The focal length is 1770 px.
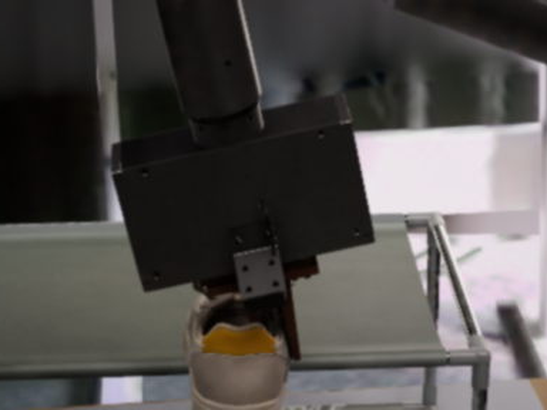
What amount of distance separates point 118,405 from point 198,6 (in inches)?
26.88

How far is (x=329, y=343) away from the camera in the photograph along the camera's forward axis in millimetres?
1300

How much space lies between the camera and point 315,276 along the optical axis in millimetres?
1409

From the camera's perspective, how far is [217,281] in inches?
42.48

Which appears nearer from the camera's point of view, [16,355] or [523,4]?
[523,4]

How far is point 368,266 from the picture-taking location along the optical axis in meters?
1.426

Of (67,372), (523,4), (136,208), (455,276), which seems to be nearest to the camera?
(523,4)

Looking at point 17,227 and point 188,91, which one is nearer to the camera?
point 188,91

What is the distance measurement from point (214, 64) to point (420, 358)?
349 millimetres

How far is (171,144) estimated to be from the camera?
1.056m

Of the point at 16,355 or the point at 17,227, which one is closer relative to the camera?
the point at 16,355

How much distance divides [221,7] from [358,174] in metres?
0.132

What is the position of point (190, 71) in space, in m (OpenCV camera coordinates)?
(-0.048, -0.076, 1.015)

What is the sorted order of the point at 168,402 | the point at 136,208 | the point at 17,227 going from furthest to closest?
the point at 168,402 → the point at 17,227 → the point at 136,208

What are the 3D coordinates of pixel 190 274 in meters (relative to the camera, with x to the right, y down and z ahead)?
(-0.050, 0.042, 1.071)

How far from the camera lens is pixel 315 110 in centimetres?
105.8

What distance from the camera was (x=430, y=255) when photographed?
4.977ft

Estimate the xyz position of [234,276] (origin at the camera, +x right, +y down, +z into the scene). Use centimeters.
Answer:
(-2.4, 4.4, 107.9)

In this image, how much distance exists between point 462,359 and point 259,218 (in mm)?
275

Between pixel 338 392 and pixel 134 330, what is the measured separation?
1.138 ft

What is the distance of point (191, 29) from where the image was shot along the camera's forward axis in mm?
1001

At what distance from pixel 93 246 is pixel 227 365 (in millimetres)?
408

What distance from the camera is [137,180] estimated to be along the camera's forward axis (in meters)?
1.041
